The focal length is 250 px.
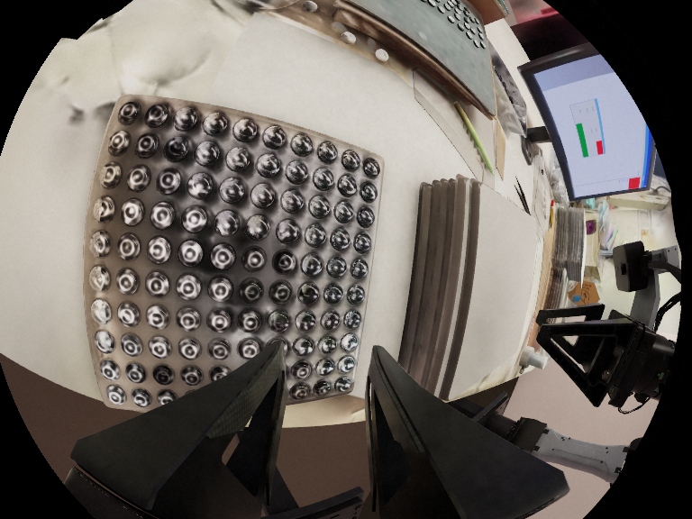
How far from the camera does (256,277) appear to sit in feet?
0.50

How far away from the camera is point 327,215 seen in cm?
17.6

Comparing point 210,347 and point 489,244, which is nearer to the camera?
point 210,347

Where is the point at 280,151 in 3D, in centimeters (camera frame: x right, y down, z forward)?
(-4.4, -7.2, 15.2)

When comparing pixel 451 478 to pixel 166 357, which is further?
pixel 166 357

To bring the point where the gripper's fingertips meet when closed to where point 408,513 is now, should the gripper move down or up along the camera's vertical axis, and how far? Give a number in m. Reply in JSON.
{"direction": "down", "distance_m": 0.016}

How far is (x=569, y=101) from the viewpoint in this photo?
240mm

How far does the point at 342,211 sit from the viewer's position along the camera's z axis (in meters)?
0.18

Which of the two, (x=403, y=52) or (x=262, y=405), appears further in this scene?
(x=403, y=52)

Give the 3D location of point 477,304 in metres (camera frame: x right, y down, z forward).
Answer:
(0.121, 0.041, 0.205)

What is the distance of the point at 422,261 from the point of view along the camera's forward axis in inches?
8.96

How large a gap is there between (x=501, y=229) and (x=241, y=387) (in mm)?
259

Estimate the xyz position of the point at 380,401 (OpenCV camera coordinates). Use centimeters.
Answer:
(1.0, 4.1, 6.4)

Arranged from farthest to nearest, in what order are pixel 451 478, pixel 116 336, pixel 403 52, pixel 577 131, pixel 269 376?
pixel 577 131, pixel 403 52, pixel 116 336, pixel 269 376, pixel 451 478

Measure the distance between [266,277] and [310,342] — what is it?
5.8 cm

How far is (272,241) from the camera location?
0.16 metres

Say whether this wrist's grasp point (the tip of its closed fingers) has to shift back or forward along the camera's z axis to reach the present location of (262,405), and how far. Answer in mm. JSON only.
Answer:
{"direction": "back", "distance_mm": 18}

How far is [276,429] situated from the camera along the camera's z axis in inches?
2.73

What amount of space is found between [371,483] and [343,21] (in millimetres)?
277

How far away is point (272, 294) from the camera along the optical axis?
15.7 cm

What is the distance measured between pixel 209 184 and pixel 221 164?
0.01 m

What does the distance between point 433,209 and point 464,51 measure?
0.739 feet

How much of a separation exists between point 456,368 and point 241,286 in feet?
0.64

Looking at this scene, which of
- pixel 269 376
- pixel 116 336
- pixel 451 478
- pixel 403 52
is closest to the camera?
pixel 451 478

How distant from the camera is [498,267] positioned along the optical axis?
0.22 m

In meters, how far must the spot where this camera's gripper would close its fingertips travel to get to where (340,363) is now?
0.11

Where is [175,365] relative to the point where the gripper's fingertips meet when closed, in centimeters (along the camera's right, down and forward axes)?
(-10.4, 3.0, 3.3)
